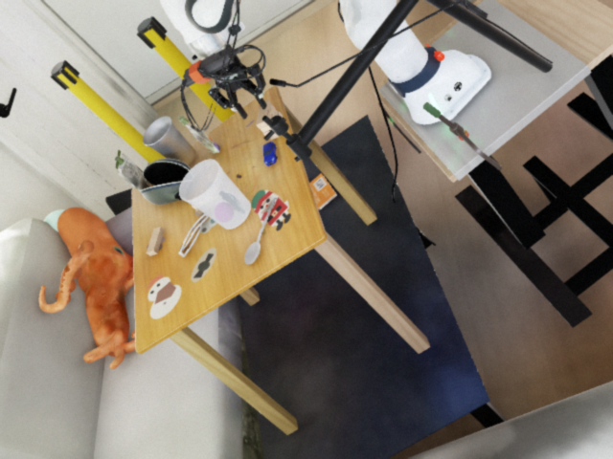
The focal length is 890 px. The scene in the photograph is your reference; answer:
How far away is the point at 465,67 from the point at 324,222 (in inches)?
30.56

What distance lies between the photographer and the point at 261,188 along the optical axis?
2.078 meters

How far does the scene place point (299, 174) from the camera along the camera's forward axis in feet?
6.646

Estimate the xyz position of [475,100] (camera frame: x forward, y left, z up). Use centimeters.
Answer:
(216.1, -41.2, 31.4)

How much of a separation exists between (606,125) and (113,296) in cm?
168.8

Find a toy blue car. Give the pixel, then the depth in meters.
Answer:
(269,160), 2.105 meters

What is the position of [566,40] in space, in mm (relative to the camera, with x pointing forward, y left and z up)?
(2130, -625, 455)

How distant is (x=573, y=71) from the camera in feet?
6.627

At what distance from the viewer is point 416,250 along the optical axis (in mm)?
2438

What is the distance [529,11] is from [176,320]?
1.189m

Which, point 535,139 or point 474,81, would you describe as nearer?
point 474,81

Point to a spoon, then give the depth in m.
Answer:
(248, 258), 1.947 m

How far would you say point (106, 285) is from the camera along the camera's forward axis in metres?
3.018

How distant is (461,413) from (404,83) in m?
0.788

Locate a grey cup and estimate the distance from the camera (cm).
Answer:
[172,144], 227.1 cm

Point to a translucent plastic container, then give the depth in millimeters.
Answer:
(210,181), 2061 millimeters

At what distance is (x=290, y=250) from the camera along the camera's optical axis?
1.890 metres

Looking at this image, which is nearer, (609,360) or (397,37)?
(397,37)

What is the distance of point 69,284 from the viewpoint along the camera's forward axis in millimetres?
2831

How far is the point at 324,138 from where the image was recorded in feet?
12.389

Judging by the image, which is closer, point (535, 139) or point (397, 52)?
point (397, 52)
